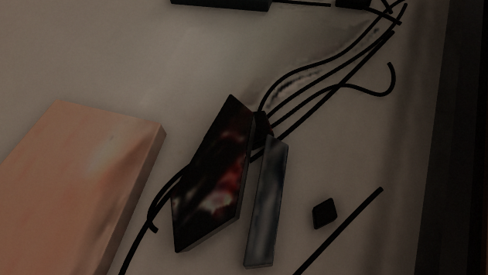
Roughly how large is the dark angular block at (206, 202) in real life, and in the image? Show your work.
Physical span ≈ 10.7 cm
Opposite edges: (177, 253), (255, 120)
Span in the image = sqrt((255 - 177)^2 + (253 - 120)^2) = 154 px
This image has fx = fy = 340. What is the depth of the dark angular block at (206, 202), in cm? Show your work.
Depth = focal length * physical span / span in the image = 340 * 10.7 / 154 = 23.6 cm
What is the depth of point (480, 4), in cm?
21.3
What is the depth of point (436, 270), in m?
0.143
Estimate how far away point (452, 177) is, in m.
0.160
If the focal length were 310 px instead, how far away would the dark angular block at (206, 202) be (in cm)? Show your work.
Depth = focal length * physical span / span in the image = 310 * 10.7 / 154 = 21.5 cm
